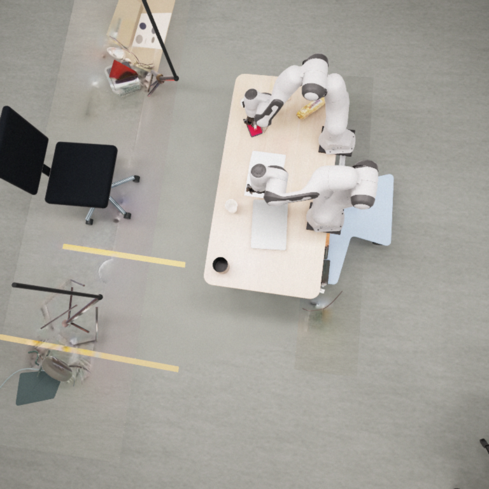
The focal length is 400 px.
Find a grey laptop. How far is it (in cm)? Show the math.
Location: (267, 226)
Endpoints: (252, 223), (287, 225)
Apparent size = √((287 − 252)² + (225 − 223)²) = 35 px
Real size ≈ 21.0 cm
Depth = focal length × real size ÷ apparent size = 400 × 21.0 ÷ 35 = 240.0 cm
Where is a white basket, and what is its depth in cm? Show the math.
Location: (116, 74)
Endpoints: (109, 83), (134, 71)
Apparent size = √((134 − 109)² + (83 − 71)²) = 28 px
Real size ≈ 24.0 cm
Depth = focal length × real size ÷ apparent size = 400 × 24.0 ÷ 28 = 342.9 cm
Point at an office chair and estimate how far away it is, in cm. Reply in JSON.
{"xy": [21, 153], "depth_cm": 251.3}
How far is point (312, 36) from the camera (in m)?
3.414
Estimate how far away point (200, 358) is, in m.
2.972
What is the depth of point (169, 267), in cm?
312.6
